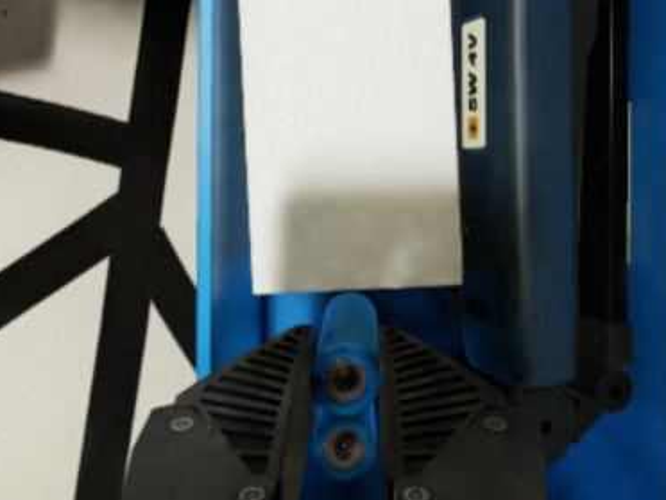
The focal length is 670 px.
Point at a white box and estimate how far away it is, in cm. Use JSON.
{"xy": [366, 90], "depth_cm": 18.2}
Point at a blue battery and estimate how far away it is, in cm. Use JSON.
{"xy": [355, 371], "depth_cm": 17.1}
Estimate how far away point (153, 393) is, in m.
0.260
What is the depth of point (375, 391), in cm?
17.1
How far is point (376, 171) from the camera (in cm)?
18.2
